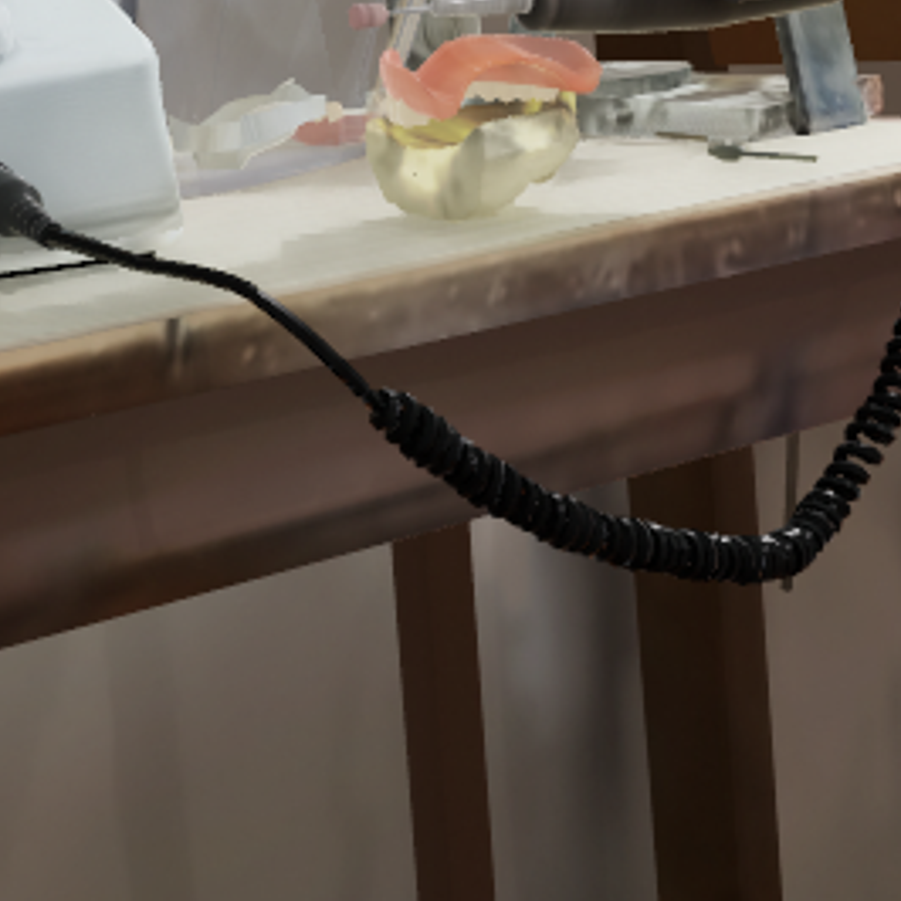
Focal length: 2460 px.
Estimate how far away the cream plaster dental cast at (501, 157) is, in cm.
73.6
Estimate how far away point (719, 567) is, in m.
0.665
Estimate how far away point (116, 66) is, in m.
0.698
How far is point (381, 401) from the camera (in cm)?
60.6
